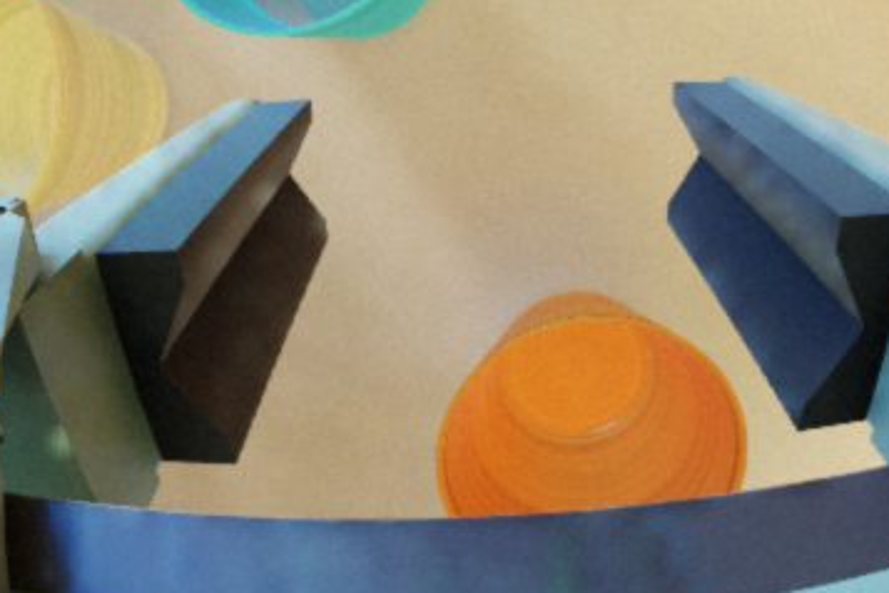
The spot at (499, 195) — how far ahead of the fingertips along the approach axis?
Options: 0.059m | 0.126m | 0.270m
0.126m
